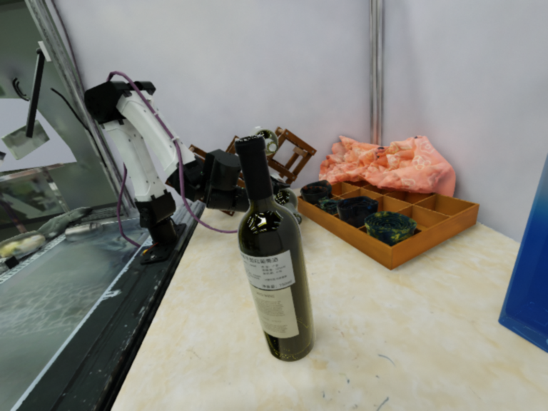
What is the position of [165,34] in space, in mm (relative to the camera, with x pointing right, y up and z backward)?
(-351, 550, -755)

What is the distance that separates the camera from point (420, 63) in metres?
0.64

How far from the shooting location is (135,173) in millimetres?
572

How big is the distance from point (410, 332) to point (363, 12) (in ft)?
3.06

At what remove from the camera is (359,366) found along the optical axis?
0.30 m

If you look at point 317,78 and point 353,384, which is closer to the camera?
point 353,384

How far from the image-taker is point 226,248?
23.99 inches

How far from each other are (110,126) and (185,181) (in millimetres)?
222

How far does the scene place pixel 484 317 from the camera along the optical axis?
327mm

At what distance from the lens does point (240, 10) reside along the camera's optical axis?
74.5 cm

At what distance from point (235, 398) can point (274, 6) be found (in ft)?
3.24

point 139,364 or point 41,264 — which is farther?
point 41,264

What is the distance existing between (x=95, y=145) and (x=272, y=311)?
916 millimetres

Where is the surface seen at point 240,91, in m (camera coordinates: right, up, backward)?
(-0.118, 0.405, -0.833)

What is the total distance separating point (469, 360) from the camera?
0.28 metres

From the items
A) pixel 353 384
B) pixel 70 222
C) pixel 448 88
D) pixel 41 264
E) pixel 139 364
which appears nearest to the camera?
pixel 353 384

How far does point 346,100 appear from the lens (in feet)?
2.85

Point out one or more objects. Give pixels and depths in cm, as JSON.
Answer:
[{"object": "dark wine bottle", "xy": [262, 260], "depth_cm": 24.7}, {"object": "brown wooden wine rack", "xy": [297, 140], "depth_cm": 73.5}, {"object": "crumpled pink sheet", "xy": [366, 162], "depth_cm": 75.6}]
